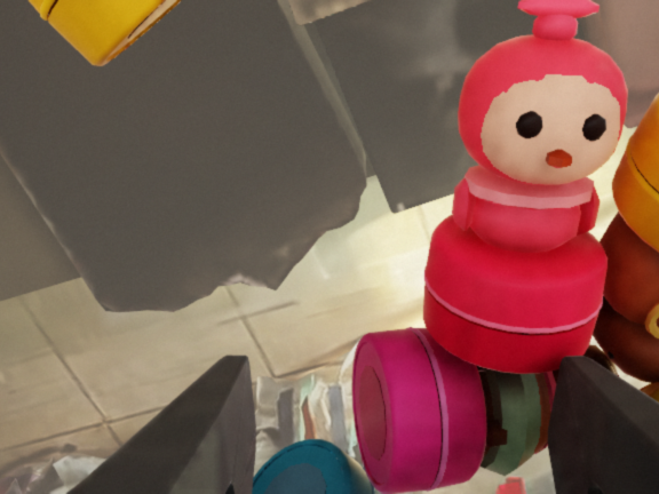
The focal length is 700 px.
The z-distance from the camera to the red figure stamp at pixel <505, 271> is 80 millimetres.
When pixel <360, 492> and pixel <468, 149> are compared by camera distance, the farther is pixel <360, 492>.
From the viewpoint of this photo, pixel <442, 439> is 90 millimetres away.
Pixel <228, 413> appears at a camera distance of 70 millimetres.
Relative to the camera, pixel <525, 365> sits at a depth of 83 millimetres.
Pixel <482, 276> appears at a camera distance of 80 millimetres.
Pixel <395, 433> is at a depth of 88 millimetres.
